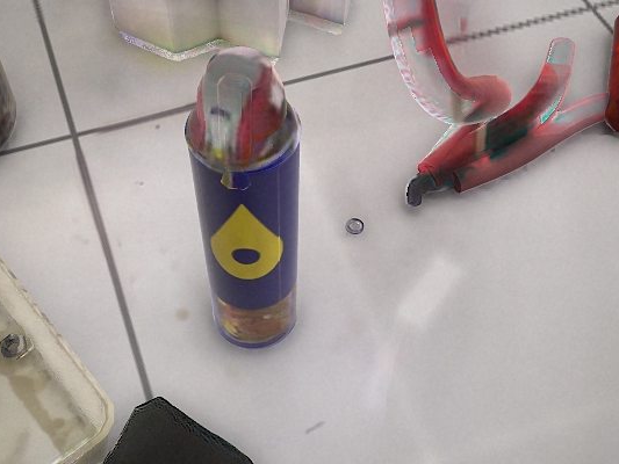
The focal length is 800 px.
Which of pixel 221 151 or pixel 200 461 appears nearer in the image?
pixel 221 151

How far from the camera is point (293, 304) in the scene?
44.9 cm

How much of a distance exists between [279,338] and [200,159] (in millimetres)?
159

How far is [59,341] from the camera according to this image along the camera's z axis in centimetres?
40.7

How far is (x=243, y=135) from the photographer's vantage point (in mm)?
318

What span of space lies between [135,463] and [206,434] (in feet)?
0.124

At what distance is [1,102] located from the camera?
20.61 inches

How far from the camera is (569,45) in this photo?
0.573m

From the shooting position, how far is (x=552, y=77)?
1.816ft

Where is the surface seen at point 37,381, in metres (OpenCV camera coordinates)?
(-0.151, 0.083, 0.445)

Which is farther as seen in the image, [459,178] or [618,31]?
[618,31]

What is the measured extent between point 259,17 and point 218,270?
0.249 meters

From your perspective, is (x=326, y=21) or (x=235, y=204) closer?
(x=235, y=204)

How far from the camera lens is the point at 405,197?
51.9cm

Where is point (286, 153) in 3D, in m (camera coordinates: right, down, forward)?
(-0.010, -0.033, 0.336)

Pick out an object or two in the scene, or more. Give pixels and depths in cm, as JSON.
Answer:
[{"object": "red handled pliers", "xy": [520, 145], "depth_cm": 53.5}, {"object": "blue spray can", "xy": [244, 226], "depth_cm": 36.3}]

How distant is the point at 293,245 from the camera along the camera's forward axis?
15.72 inches

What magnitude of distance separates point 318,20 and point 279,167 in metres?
0.325
